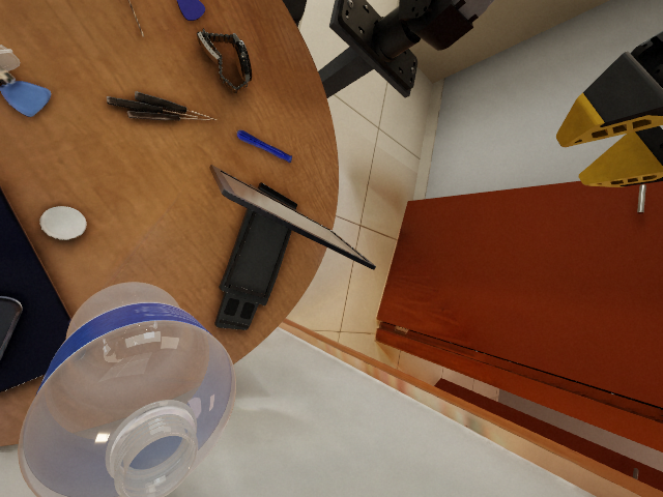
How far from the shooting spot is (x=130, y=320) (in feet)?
0.469

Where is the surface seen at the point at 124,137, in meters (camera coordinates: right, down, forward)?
(-0.213, -0.115, 0.286)

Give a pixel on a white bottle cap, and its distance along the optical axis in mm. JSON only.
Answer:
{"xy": [64, 216], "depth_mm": 252}

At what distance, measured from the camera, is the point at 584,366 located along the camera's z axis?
0.966 metres

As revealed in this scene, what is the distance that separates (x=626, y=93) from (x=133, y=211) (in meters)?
0.450

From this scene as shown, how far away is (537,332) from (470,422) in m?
0.853

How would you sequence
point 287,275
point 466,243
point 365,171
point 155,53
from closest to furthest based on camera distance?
point 155,53 → point 287,275 → point 466,243 → point 365,171

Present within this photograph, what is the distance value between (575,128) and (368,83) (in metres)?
1.581

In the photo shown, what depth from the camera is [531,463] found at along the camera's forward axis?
401 mm

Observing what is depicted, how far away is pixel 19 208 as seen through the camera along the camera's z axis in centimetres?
24.2

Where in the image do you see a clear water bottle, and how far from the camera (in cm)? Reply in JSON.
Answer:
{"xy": [91, 431], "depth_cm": 10.9}

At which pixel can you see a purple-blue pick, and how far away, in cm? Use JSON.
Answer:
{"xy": [191, 8], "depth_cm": 31.8}

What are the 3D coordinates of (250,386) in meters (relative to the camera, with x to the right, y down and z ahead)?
(-0.137, 0.233, 0.467)

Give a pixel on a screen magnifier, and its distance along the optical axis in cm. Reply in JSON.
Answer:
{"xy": [258, 268], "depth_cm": 37.3}

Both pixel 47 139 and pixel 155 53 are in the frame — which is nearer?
pixel 47 139

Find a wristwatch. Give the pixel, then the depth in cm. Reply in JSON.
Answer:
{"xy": [241, 49], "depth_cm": 31.8}

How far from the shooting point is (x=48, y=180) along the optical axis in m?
0.253

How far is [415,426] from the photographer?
1.458ft

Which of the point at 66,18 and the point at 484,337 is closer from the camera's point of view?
the point at 66,18

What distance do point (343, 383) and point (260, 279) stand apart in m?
0.328

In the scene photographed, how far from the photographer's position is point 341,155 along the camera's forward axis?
1.475 metres

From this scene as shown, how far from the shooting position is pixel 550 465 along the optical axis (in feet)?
1.262
